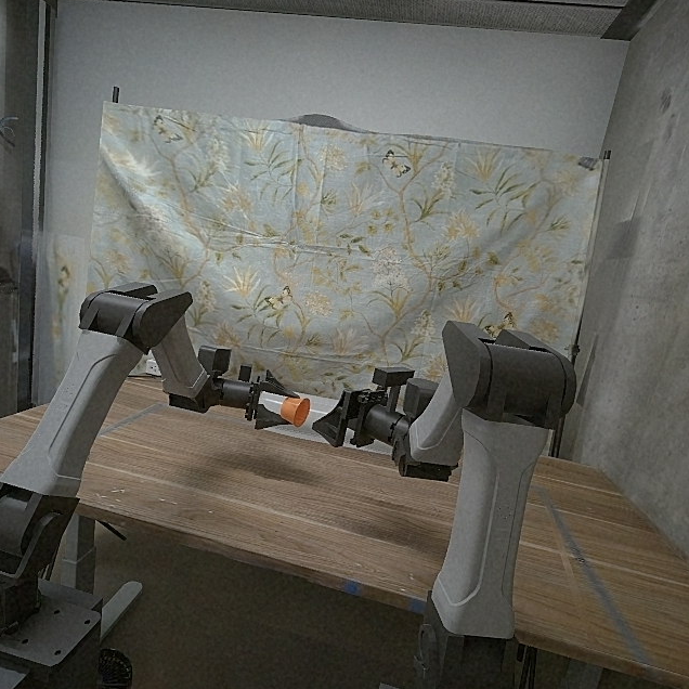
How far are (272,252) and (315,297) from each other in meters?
0.20

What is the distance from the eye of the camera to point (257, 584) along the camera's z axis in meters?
1.71

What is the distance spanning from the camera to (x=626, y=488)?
3.501 feet

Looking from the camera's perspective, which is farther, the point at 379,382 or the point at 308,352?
the point at 308,352

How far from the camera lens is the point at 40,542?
17.61 inches

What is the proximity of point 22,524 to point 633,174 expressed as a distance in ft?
5.97

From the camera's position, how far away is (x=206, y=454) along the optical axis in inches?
36.54

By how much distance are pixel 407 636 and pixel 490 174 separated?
1.67m

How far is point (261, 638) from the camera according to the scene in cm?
147.6

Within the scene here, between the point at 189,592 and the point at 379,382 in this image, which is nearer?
the point at 379,382

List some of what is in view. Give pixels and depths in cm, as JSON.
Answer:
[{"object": "orange cup", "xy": [295, 407], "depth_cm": 81.5}]

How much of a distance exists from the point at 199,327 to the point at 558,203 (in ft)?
3.87

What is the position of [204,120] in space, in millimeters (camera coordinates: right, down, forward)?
(-428, -682, 1255)

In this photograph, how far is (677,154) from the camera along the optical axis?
3.820ft

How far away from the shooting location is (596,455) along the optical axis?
1.25m

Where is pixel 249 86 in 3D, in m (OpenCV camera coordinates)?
(-0.454, -1.239, 1.973)

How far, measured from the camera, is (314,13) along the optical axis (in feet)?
6.08

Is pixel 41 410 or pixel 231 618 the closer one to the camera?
pixel 41 410
